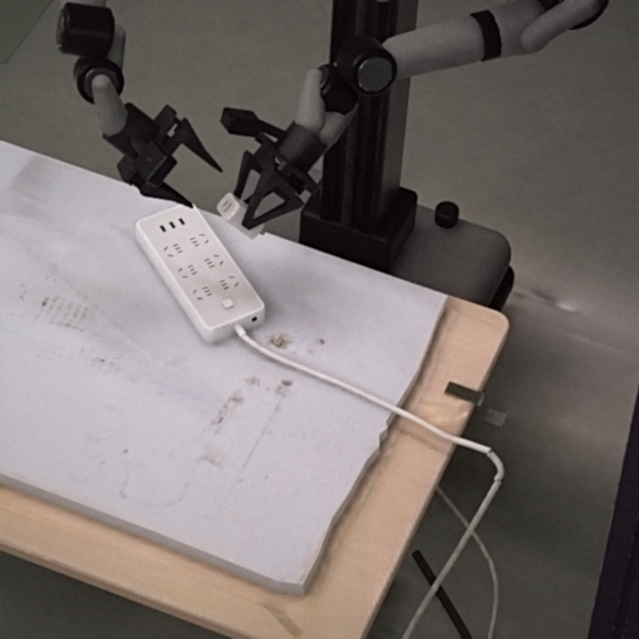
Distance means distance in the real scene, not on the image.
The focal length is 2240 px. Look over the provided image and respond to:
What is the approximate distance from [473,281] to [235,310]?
807 millimetres

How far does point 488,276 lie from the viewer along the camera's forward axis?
363.0cm

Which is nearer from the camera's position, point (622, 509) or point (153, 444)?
point (622, 509)

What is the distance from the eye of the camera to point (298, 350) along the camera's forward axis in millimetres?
2886

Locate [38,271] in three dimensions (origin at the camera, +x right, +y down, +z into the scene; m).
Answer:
(-0.371, -0.064, 2.956)

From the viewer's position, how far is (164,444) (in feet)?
9.12

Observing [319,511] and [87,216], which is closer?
[319,511]

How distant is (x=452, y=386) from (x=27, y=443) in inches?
21.62

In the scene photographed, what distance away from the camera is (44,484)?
273.3 cm

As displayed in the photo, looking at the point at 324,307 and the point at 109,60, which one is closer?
the point at 109,60

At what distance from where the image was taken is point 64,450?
2.77m

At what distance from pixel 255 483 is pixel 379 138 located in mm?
824

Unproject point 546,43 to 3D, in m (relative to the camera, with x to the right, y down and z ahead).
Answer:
(0.290, -0.352, 2.855)

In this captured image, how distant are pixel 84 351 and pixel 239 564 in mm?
381

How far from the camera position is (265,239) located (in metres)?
3.01

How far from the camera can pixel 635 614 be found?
1.55 m

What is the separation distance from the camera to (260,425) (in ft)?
9.20
